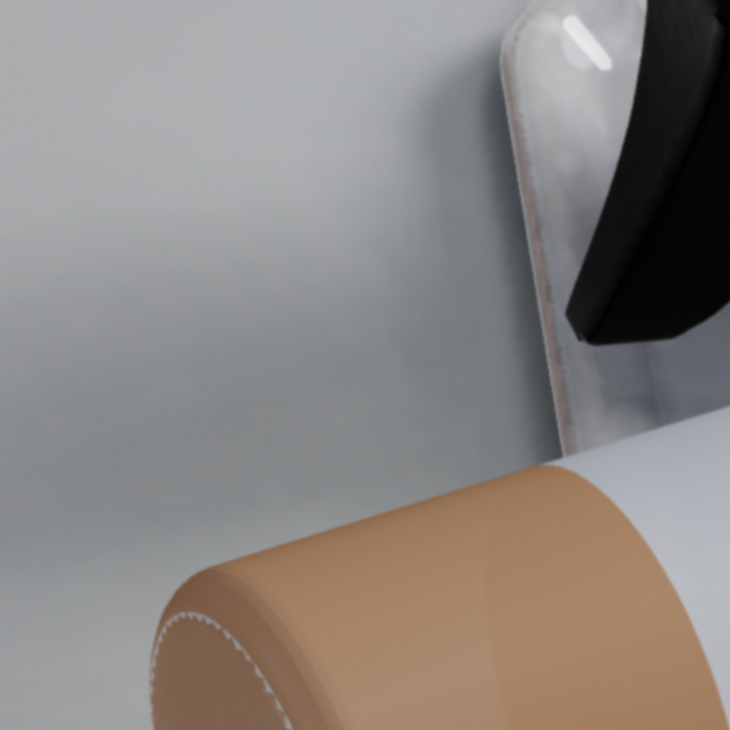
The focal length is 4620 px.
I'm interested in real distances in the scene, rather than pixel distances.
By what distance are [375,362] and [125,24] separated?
0.10 meters

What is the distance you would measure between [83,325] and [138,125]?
0.05m

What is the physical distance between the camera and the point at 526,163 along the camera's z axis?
2.432 ft

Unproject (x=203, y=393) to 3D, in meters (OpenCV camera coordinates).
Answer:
(-0.025, 0.004, 0.722)

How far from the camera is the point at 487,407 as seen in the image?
28.23 inches

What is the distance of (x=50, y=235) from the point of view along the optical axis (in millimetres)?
752

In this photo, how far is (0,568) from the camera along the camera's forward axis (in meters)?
0.69

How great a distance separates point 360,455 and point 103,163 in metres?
0.08

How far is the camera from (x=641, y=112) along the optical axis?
608 millimetres

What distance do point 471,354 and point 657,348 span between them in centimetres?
3.0

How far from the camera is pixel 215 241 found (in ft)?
2.46

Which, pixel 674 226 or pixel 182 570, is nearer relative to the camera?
pixel 674 226

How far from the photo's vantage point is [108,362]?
728 millimetres

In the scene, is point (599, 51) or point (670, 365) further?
point (599, 51)

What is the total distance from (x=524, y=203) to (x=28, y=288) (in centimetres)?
8.1

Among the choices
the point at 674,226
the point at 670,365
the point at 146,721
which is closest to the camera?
the point at 674,226

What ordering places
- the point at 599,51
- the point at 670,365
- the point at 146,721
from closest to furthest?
the point at 146,721
the point at 670,365
the point at 599,51

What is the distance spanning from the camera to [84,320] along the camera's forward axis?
73.6 cm

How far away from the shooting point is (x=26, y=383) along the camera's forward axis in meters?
0.73

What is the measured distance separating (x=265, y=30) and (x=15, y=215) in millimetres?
62

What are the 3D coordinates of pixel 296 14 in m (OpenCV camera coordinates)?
(-0.012, -0.060, 0.792)

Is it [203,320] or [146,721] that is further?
[203,320]

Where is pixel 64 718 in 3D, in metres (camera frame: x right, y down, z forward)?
(-0.044, 0.051, 0.672)
